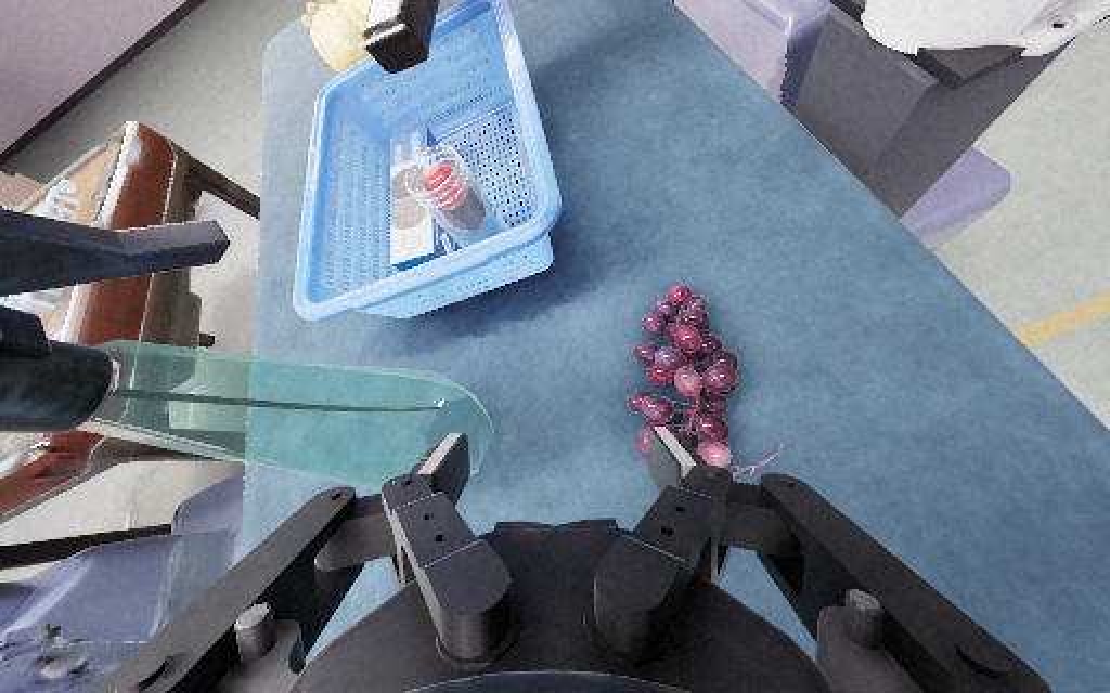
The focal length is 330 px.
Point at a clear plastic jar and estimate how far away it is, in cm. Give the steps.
Pixel: (445, 202)
Opposite edges: (431, 214), (477, 182)
Size in the image = √((477 - 431)² + (214 - 182)²) = 56 px
Physical size ≈ 4.9 cm
Depth = focal length × physical size / size in the image = 330 × 4.9 / 56 = 28.9 cm
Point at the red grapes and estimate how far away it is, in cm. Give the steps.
Pixel: (718, 358)
Opposite edges: (648, 370), (736, 378)
Size in the image = √((736 - 648)² + (378 - 370)²) = 88 px
Physical size ≈ 6.1 cm
Depth = focal length × physical size / size in the image = 330 × 6.1 / 88 = 22.9 cm
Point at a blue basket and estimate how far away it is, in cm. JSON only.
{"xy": [519, 92], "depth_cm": 30.0}
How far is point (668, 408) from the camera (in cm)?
24.6
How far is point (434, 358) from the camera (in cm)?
36.5
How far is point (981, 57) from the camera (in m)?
0.279
